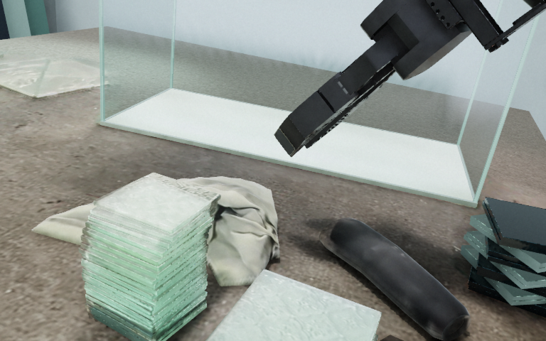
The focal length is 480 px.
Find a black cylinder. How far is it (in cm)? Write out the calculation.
Location: (362, 241)
Endpoints: (332, 222), (464, 331)
Size in the image = √((464 − 332)² + (331 − 222)²) = 171 px
Physical size ≈ 15.9 cm
Depth = focal length × physical size ÷ size in the image = 480 × 15.9 ÷ 171 = 44.6 cm
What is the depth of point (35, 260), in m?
0.438
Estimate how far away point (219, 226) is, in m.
0.476
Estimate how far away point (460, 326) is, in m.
0.412
